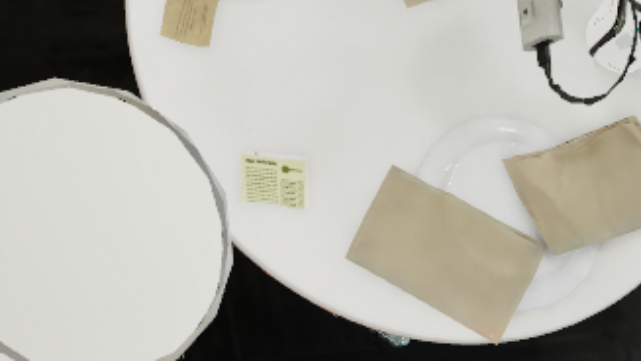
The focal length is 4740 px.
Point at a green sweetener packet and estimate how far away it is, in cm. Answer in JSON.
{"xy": [285, 181], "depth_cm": 432.0}
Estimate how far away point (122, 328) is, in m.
2.629
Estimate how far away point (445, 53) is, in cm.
444.0
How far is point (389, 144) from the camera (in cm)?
438.1
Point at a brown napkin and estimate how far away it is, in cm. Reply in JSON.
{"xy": [592, 193], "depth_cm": 444.1}
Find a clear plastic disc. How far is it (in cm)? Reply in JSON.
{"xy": [467, 175], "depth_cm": 438.8}
